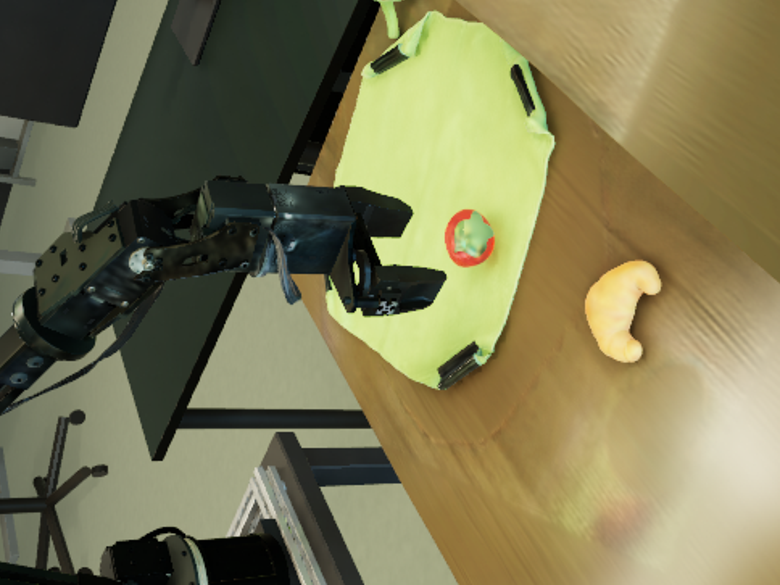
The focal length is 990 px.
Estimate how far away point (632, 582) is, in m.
0.60
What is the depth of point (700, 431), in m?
0.58
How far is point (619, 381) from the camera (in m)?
0.63
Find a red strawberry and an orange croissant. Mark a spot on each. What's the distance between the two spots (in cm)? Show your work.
Red strawberry: at (468, 229), depth ≈ 73.2 cm
Orange croissant: at (611, 308), depth ≈ 61.8 cm
Offset across the image ≈ 10.0 cm
Depth offset = 73.2 - 61.8 = 11.4 cm
Straight-line distance = √(offset across the image² + depth offset²) = √(10.0² + 11.4²) = 15.2 cm
